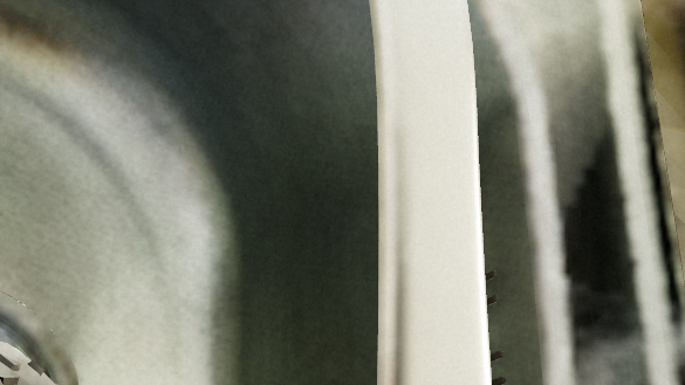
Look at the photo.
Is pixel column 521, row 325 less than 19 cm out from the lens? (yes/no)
no
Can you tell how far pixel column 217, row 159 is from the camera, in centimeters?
61.0 cm
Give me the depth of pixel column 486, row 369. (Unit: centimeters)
6.7 cm
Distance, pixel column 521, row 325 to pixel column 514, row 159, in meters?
0.060 m
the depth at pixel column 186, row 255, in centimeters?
61.1 cm
